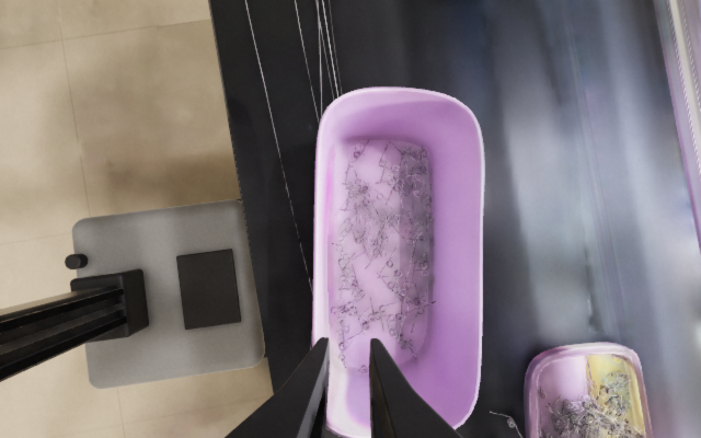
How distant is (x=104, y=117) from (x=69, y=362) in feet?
2.641

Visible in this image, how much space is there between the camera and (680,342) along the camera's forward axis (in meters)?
0.187

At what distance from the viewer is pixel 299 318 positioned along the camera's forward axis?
0.180 m

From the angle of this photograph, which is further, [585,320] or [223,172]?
[223,172]

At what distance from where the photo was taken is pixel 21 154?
1026mm

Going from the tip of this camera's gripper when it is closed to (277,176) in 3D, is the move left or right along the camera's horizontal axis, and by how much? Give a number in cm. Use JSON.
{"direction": "left", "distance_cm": 4.2}

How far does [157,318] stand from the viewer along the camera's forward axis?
843 millimetres

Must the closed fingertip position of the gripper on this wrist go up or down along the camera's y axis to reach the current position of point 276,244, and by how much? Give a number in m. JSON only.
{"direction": "up", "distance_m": 0.031}

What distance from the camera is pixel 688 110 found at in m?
0.095

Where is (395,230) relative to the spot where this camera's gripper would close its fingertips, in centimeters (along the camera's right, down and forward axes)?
(2.6, -4.0, 7.0)

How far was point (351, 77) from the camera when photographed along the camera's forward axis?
0.185 metres

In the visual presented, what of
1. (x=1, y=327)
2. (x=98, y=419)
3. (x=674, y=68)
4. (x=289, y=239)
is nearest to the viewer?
(x=674, y=68)

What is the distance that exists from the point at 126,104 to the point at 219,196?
43.2 centimetres

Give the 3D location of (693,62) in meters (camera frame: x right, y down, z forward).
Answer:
(0.104, -0.047, 0.095)

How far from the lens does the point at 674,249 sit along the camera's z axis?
188mm

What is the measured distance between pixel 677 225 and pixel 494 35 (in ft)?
0.518

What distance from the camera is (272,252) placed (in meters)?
0.181

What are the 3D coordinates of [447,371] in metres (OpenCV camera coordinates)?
(0.047, 0.074, 0.152)

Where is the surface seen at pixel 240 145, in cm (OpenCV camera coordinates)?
(-6.4, -4.3, 18.2)

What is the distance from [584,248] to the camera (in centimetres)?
18.6

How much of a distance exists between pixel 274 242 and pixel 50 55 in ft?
4.552

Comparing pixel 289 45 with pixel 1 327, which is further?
pixel 1 327

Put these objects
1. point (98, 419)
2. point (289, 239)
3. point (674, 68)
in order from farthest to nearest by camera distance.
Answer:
point (98, 419) → point (289, 239) → point (674, 68)

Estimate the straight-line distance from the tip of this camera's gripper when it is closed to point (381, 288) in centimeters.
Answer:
7.2

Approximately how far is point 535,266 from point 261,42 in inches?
8.17

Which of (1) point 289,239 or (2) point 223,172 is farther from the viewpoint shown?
(2) point 223,172

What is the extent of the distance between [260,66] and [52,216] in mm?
1252
